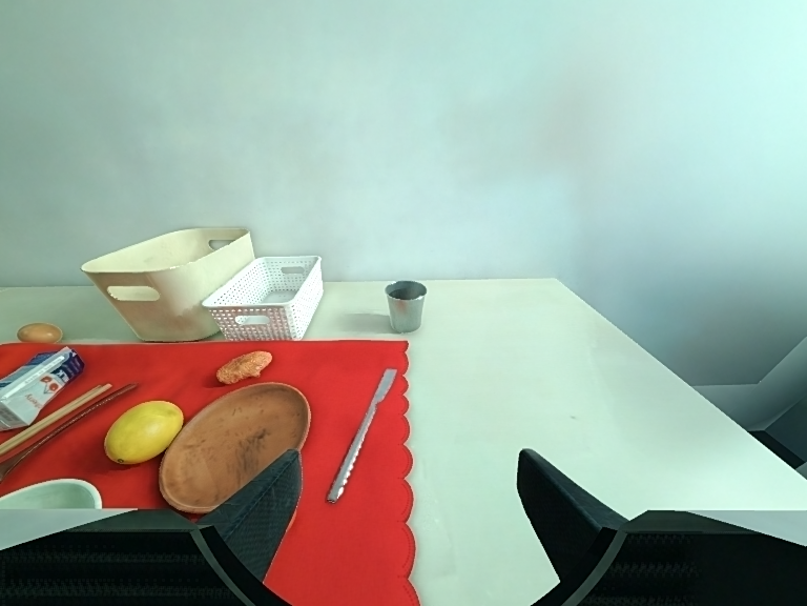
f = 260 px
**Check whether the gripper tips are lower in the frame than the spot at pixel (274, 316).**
yes

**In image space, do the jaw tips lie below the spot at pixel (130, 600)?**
no

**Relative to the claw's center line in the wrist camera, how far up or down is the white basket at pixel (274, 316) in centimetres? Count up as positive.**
+1.1

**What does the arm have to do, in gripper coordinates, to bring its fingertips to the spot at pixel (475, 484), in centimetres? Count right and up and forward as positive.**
+7.2, -13.3, +13.1

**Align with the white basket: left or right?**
left

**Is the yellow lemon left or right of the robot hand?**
left

